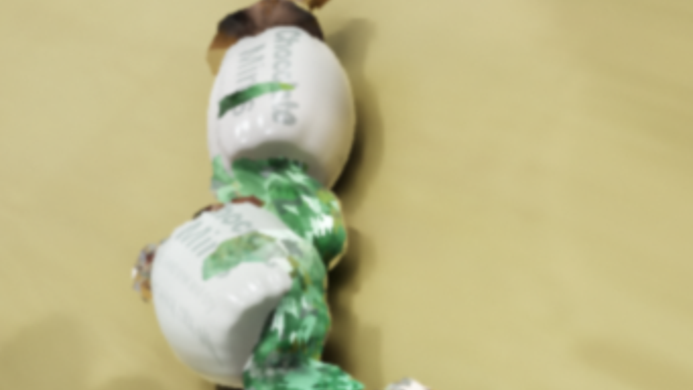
### Which has the larger depth value, the point at (x=299, y=39) or the point at (x=568, y=332)?
The point at (x=299, y=39)

### Please report the distance between the lens and the wrapped mint at pixel (x=293, y=128).
About 21.3 cm

### Not the pixel distance, the real one: how far is the point at (x=568, y=332) from the wrapped mint at pixel (x=293, y=128)?
About 5.1 cm

### What depth would a depth sensor at the camera report for the point at (x=551, y=173)?
About 19.7 cm

### Let me know the depth of the point at (x=478, y=328).
About 18.7 cm

